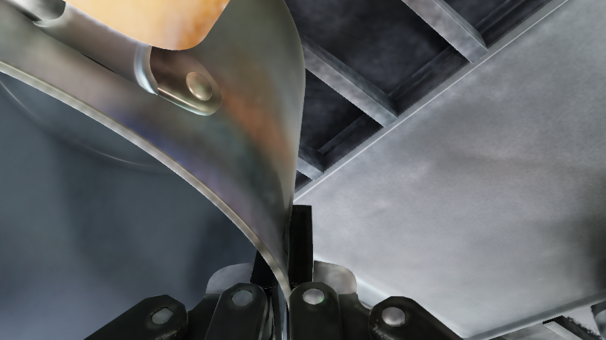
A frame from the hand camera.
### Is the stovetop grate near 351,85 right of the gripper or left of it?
right

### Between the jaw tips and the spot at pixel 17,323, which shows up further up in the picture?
the jaw tips

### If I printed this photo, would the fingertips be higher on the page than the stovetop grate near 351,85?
no

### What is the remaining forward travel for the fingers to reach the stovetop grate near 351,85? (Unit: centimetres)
8.9

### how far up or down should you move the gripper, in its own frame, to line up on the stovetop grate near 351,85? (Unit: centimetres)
up 2.1

